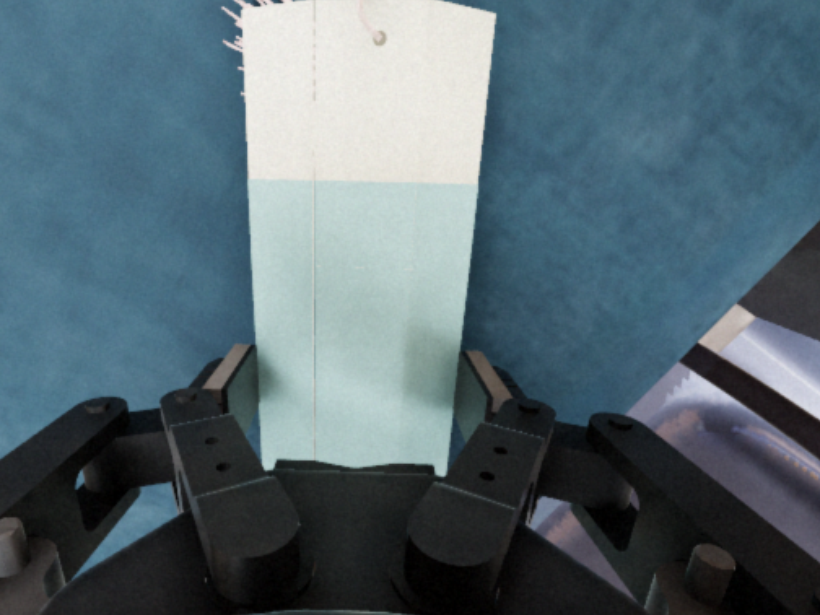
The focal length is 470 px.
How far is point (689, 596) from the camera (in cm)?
7.1
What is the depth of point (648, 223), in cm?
17.0
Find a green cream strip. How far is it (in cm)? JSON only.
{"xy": [417, 103], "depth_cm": 12.0}
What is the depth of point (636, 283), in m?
0.178
